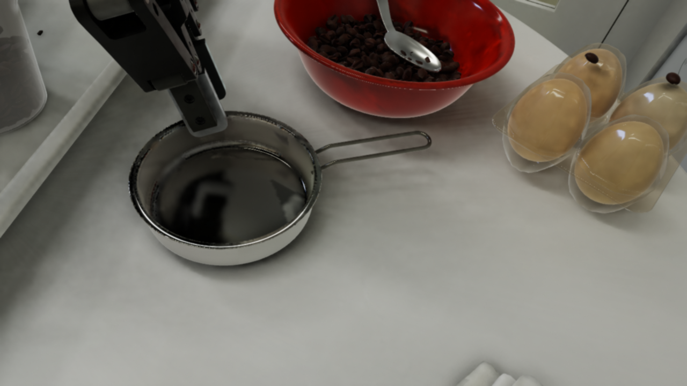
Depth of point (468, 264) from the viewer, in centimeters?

Approximately 25.1 cm

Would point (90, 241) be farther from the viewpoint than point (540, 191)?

Nope

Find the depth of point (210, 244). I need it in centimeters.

Approximately 21.2 cm

